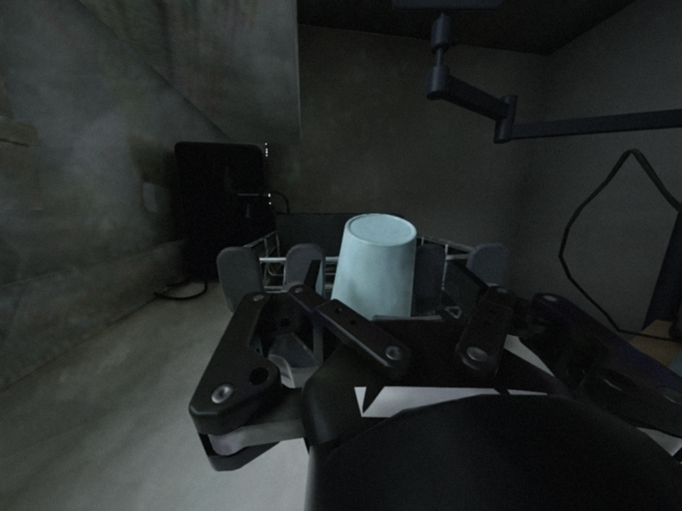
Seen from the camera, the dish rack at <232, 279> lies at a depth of 21 centimetres.
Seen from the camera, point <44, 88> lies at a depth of 29 centimetres.
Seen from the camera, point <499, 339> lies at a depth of 8 centimetres.
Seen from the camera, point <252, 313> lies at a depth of 9 centimetres.
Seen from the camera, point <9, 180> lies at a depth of 24 centimetres.
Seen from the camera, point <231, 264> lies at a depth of 21 centimetres.
